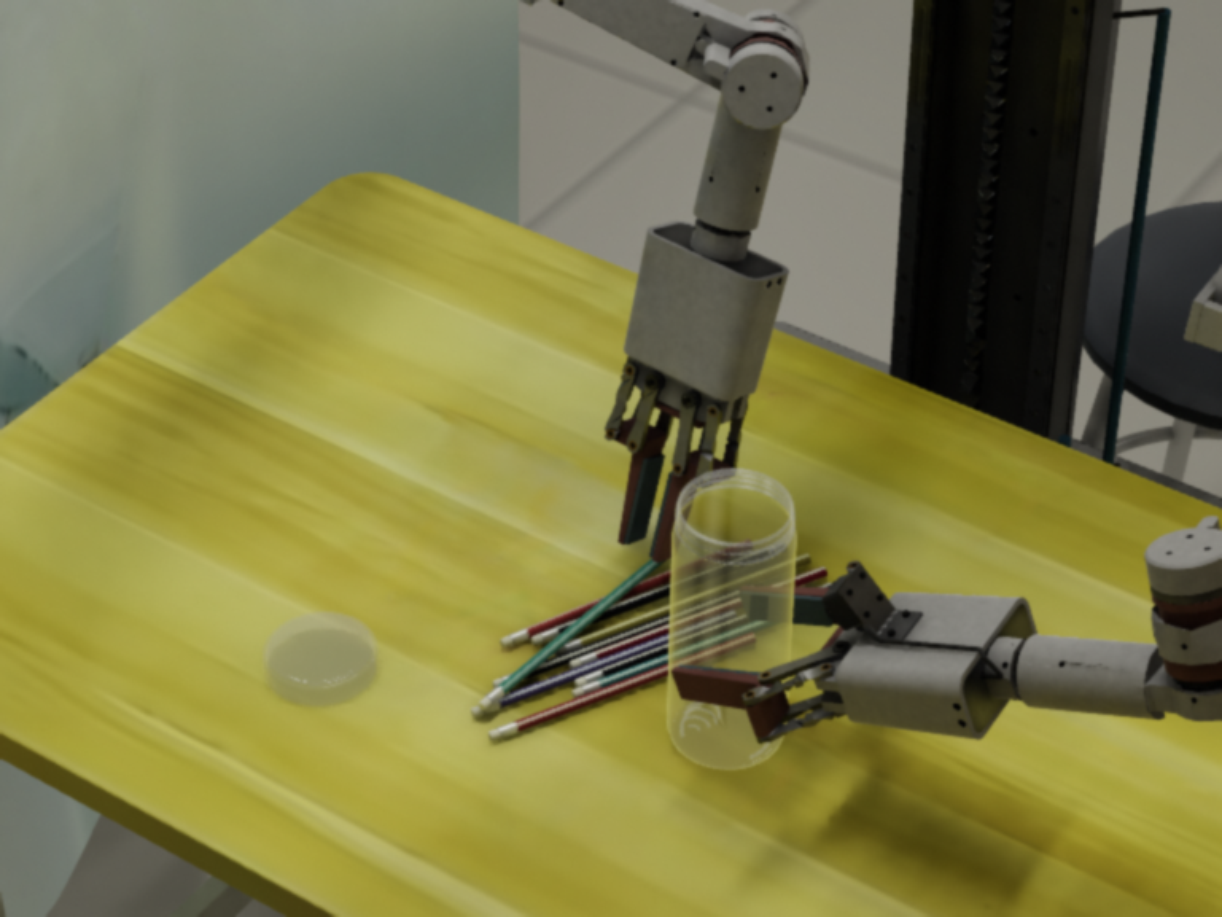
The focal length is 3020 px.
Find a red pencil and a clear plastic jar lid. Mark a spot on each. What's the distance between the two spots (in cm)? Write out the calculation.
Red pencil: at (546, 714), depth: about 182.0 cm
Clear plastic jar lid: at (347, 655), depth: about 185.2 cm
Gap in the image plane: about 12.7 cm
Depth gap = 185.2 - 182.0 = 3.2 cm
Distance = sqrt(gap in the image plane^2 + depth gap^2) = sqrt(12.7^2 + 3.2^2) = 13.1 cm
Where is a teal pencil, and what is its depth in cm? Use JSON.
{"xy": [575, 631], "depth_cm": 186.8}
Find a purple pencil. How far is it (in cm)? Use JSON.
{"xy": [624, 655], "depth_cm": 185.9}
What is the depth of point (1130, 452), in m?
3.169
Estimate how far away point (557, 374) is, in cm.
208.5
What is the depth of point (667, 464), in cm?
201.0
